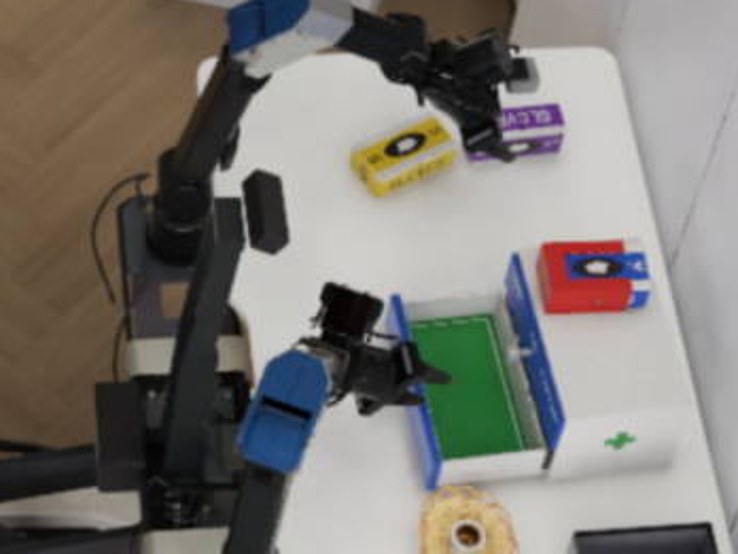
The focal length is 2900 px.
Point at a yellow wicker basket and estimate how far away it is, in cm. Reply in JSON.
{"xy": [433, 523], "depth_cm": 359.2}
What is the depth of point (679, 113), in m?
3.848
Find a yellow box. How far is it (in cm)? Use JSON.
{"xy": [410, 147], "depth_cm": 392.7}
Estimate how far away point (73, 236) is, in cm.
472.6
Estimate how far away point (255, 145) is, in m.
3.945
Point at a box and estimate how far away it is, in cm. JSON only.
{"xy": [624, 268], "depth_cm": 367.1}
